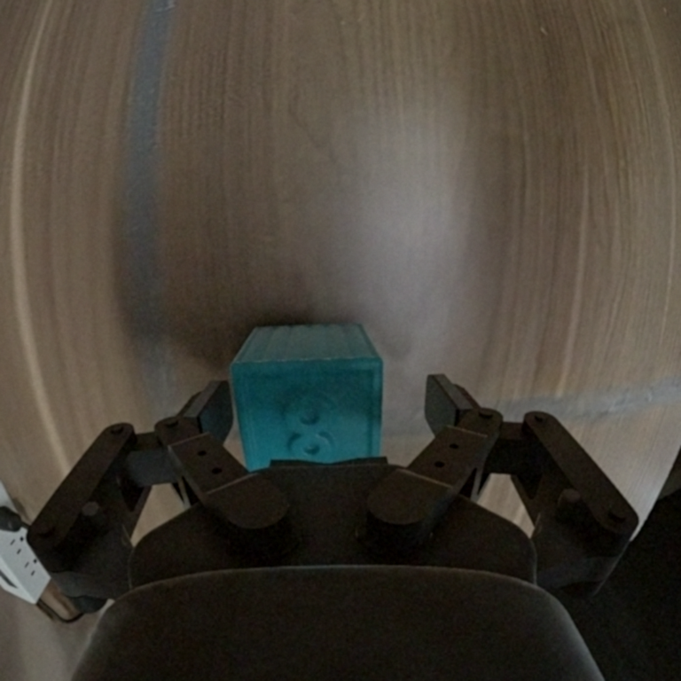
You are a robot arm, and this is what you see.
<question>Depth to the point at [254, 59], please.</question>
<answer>13 cm.</answer>
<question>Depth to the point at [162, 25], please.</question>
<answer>12 cm.</answer>
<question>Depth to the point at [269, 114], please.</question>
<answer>14 cm.</answer>
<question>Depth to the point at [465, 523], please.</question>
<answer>6 cm.</answer>
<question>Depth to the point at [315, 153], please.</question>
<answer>15 cm.</answer>
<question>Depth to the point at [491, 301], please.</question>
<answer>17 cm.</answer>
